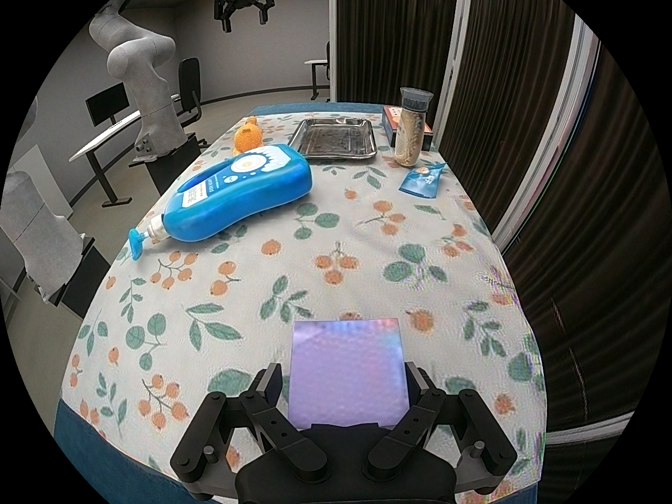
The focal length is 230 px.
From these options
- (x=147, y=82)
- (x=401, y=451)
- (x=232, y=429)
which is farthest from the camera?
(x=147, y=82)

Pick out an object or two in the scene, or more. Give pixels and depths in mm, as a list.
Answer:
- blue snack packet (428,179): 353 mm
- blue pump bottle (192,203): 253 mm
- beige bottle (410,154): 384 mm
- steel tray (314,134): 521 mm

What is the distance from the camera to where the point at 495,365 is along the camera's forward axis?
173 millimetres

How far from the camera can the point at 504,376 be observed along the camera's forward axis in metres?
0.16

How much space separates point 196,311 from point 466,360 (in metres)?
0.28

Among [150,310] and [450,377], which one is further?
[150,310]

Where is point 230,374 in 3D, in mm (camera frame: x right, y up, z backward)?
(-98, -113, -180)

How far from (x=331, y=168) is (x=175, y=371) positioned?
0.39 metres

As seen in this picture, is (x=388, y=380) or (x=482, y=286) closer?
(x=388, y=380)

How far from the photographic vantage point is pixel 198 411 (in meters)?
0.08

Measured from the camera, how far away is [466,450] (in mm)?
64

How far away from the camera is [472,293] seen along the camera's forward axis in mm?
225

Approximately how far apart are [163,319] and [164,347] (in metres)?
0.03

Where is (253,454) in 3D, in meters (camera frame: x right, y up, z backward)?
(-0.068, -0.167, -0.133)

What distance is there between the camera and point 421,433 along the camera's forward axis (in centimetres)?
7.0

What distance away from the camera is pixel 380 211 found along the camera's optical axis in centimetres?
32.4

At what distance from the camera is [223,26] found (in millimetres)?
321

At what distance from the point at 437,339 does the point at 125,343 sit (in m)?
0.35
